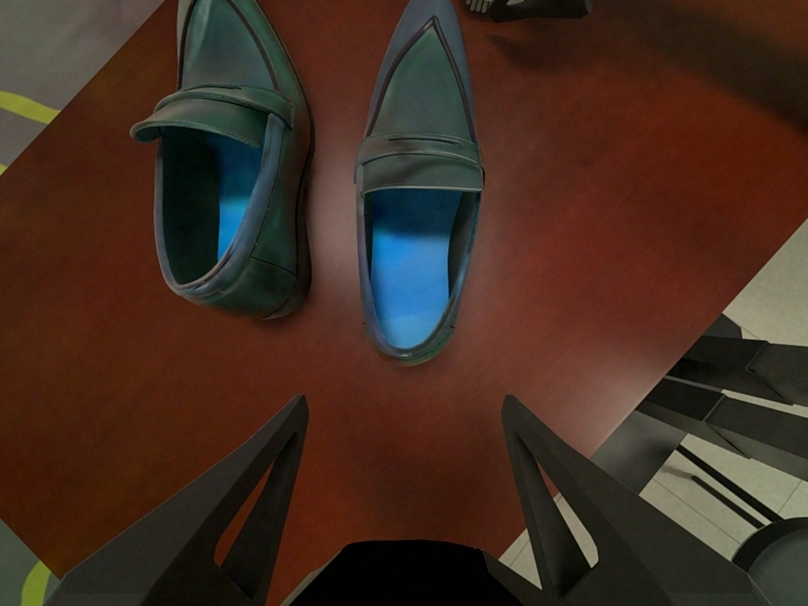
Is the gripper going to be short of the dark green leather loafer located at (411, 279) even after moving 6 cm in the direction it points? Answer: yes
Relative to the gripper, is pixel (41, 250) on the left? Answer: yes
Where is pixel (41, 250) vertically relative to where my hand is pointing, in the wrist camera image? Answer: 0.4 cm up
Is the gripper going to be short of pixel (158, 390) even after moving 19 cm in the direction it points? Answer: no
In a straight line, how far is pixel (480, 340) from the fingertips? Answer: 15.2 cm
